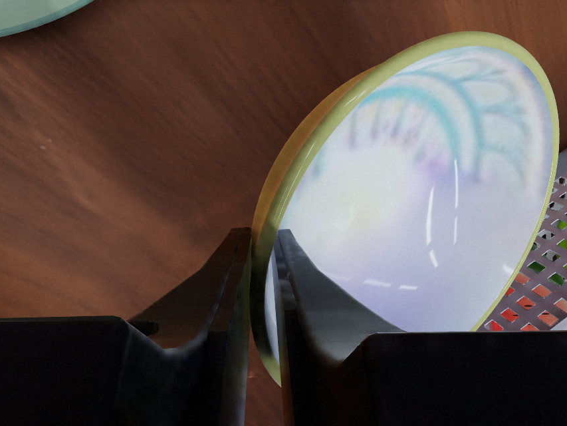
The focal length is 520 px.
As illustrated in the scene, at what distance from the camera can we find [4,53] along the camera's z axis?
0.177 m

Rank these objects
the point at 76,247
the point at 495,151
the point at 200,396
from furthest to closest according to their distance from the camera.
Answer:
the point at 76,247, the point at 495,151, the point at 200,396

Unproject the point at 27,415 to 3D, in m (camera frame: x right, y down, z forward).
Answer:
(-0.016, 0.013, 0.033)

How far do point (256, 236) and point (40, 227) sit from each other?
124mm

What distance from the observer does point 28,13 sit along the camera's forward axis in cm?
15.3

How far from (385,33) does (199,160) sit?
104mm

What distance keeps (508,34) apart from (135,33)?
0.194 metres

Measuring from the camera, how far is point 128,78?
0.199 metres

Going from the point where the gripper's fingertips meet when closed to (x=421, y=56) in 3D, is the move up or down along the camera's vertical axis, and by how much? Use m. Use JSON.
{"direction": "up", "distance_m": 0.039}

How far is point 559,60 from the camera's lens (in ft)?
0.989

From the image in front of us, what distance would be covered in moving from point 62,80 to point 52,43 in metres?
0.013

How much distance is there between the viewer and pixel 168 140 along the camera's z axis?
219mm

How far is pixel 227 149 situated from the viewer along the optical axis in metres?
0.234

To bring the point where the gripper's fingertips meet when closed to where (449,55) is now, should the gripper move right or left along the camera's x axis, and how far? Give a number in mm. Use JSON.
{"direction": "right", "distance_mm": 49}

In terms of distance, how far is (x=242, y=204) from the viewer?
0.253m

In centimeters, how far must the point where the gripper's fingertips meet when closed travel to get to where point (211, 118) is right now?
9.3

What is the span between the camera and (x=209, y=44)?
206 mm

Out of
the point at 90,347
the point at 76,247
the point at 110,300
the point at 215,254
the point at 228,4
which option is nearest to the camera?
the point at 90,347

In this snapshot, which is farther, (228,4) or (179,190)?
(179,190)

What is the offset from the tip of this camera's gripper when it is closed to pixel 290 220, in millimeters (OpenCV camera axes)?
(9, 0, 18)

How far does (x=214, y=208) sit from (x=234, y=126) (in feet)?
0.137

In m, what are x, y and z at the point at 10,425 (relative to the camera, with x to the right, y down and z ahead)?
(-0.017, 0.013, 0.032)

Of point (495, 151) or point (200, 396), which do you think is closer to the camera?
point (200, 396)

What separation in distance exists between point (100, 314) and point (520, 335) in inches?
9.42

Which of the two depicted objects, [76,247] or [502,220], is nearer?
[502,220]

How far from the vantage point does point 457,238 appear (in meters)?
0.199

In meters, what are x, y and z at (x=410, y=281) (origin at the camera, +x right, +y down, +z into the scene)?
(0.049, 0.026, 0.200)
